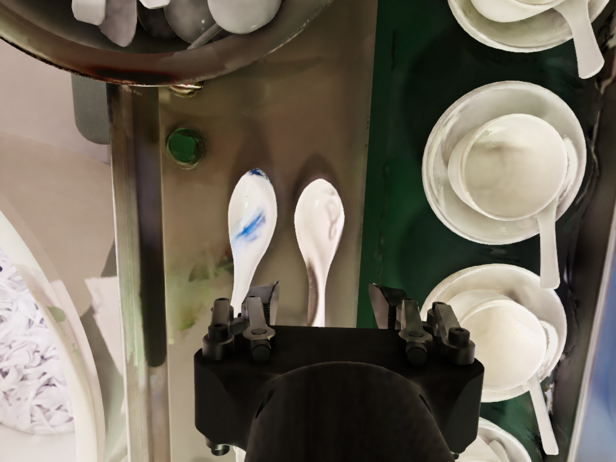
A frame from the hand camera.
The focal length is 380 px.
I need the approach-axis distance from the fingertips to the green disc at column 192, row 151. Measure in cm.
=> Looks like 4.7 cm.
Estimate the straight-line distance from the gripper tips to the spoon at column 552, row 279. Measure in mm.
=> I estimate 153 mm.
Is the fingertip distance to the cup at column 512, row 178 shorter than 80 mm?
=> No.
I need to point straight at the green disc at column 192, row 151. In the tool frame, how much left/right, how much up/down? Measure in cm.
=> Move the gripper 9.4 cm to the left and 8.6 cm up.
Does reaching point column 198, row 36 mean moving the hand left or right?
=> Looks like left.
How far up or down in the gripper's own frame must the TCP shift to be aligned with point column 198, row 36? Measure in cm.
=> For the arm to point straight at point column 198, row 36, its up/down shift in the gripper frame is 15.2 cm up.
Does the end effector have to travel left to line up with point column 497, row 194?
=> No.
